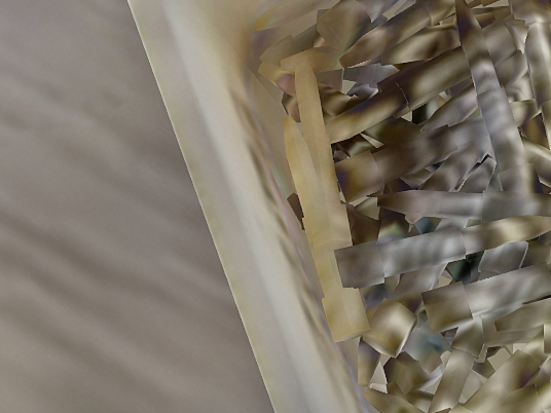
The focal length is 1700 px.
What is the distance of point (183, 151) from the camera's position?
22.6cm

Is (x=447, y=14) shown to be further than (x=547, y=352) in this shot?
Yes

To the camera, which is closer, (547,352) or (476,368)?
(547,352)

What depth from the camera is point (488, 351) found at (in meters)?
0.251

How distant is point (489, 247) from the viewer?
9.44 inches

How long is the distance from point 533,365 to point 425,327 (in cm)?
1.8

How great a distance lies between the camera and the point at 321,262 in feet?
0.786

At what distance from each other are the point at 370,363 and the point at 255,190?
0.030 metres

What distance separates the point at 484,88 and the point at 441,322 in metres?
0.035

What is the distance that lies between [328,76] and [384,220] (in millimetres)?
24

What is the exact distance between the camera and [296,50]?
0.261 meters

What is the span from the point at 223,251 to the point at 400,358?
0.126 feet

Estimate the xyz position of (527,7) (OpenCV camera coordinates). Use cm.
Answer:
(3.7, -2.9, 24.8)

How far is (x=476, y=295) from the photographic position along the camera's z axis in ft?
0.774

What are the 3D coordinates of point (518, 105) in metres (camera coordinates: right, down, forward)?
(0.036, -0.015, 0.248)

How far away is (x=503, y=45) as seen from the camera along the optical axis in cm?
24.9

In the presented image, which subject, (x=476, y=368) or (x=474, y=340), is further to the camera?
(x=476, y=368)

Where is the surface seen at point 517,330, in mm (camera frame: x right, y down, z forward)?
(34, 17, 235)

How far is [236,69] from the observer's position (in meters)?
0.257

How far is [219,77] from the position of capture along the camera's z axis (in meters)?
0.247
